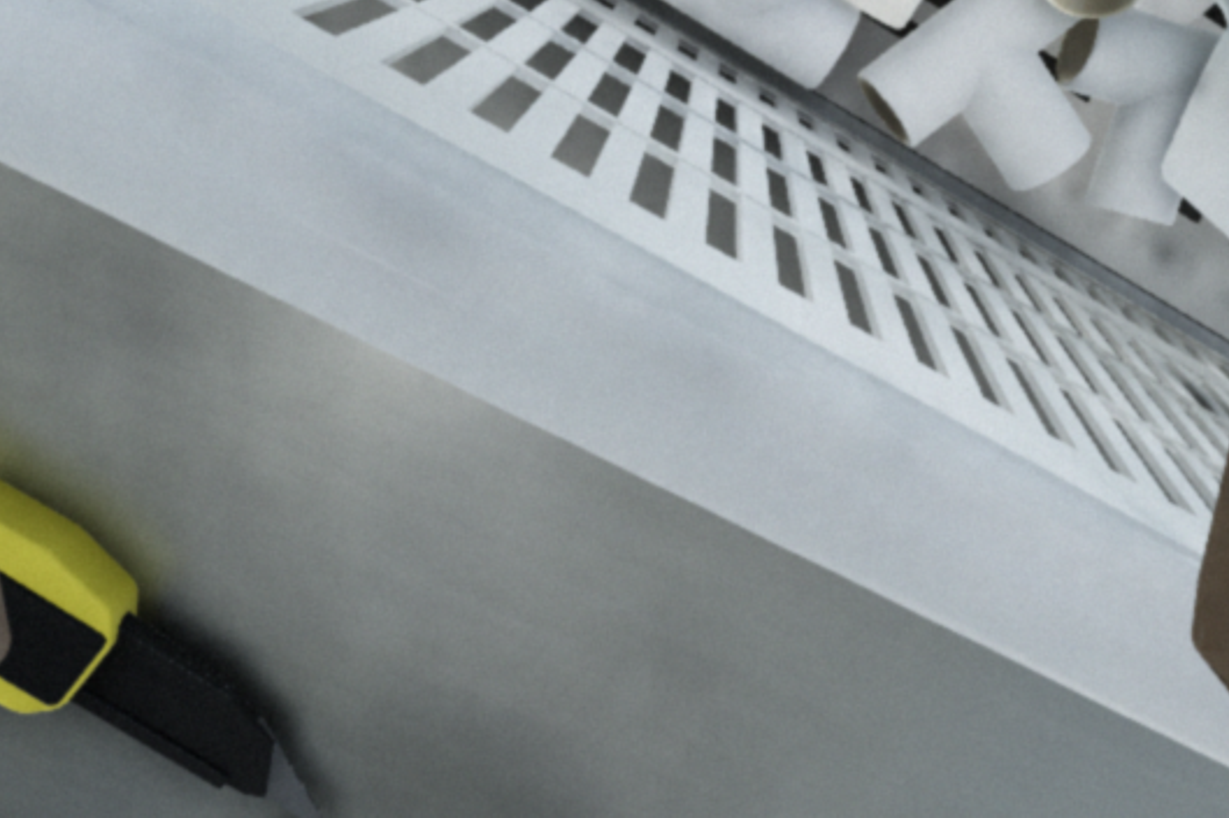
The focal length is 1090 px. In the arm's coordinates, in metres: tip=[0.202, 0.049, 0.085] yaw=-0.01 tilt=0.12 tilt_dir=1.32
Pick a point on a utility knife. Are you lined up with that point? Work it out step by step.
Utility knife: pixel (77, 654)
Going straight down, the gripper lands at: (621, 375)
Offset right in the picture ≈ -0.108 m
Offset up in the picture ≈ -0.093 m
Picture right, in the arm's axes = (cos(yaw), sin(yaw)) = (cos(-0.01), sin(-0.01)) = (1.000, -0.010)
Picture up, in the arm's axes = (-sin(yaw), cos(yaw)) = (0.010, 1.000)
Move = offset right × picture right + offset up × picture up = -0.108 × (1.000, -0.010) + (-0.093) × (0.010, 1.000) = (-0.109, -0.092) m
New position = tip + move = (0.202, 0.049) + (-0.109, -0.092) = (0.093, -0.043) m
Distance to move = √((-0.109)² + (-0.092)²) = 0.143 m
Lined up (within 0.02 m)? 0.143 ≥ 0.02, so no
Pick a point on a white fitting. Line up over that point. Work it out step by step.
White fitting: pixel (1000, 47)
Going straight down, the gripper lands at: (621, 375)
Offset right in the picture ≈ 0.073 m
Offset up in the picture ≈ 0.033 m
Picture right, in the arm's axes = (cos(yaw), sin(yaw)) = (cos(-0.01), sin(-0.01)) = (1.000, -0.010)
Picture up, in the arm's axes = (-sin(yaw), cos(yaw)) = (0.010, 1.000)
Move = offset right × picture right + offset up × picture up = 0.073 × (1.000, -0.010) + 0.033 × (0.010, 1.000) = (0.073, 0.032) m
New position = tip + move = (0.202, 0.049) + (0.073, 0.032) = (0.275, 0.081) m
Distance to move = √(0.073² + 0.032²) = 0.080 m
Lined up before the move (within 0.02 m)? 0.080 ≥ 0.02, so no
